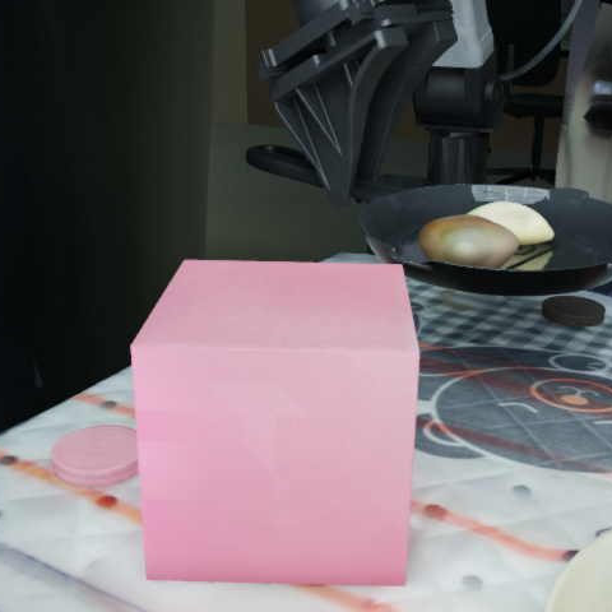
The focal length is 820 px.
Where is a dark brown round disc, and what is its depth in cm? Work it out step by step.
Position in the image: (580, 310)
Edges: (541, 311), (605, 311)
Size in the image = 605 - 541 = 64 px
True size ~ 4.3 cm
Distance from the camera = focal length * true size / size in the image = 820 * 4.3 / 64 = 55.1 cm
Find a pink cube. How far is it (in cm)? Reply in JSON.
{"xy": [277, 429], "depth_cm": 29.4}
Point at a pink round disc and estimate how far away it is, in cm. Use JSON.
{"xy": [116, 458], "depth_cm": 38.6}
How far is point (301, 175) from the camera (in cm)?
54.3
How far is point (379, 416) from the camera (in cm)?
29.1
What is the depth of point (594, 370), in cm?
50.2
